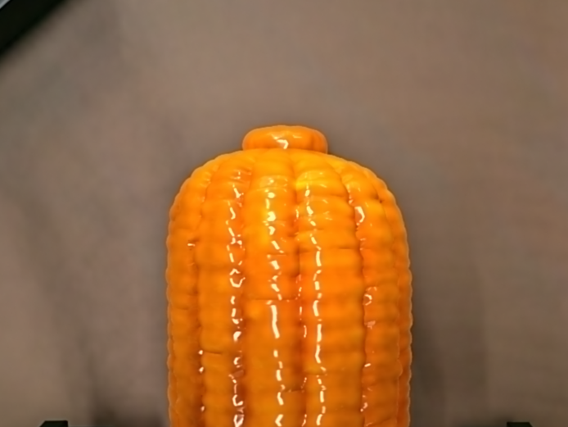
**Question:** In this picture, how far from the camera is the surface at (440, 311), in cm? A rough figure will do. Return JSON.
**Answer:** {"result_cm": 14}

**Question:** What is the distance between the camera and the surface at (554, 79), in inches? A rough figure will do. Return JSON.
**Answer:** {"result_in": 5}

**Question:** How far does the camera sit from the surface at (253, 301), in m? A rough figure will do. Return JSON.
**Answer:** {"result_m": 0.09}

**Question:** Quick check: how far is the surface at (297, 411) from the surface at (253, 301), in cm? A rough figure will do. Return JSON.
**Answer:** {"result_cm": 2}

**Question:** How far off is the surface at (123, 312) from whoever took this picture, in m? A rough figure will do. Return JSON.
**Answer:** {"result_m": 0.14}

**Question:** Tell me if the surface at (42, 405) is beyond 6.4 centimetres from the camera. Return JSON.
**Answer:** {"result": true}

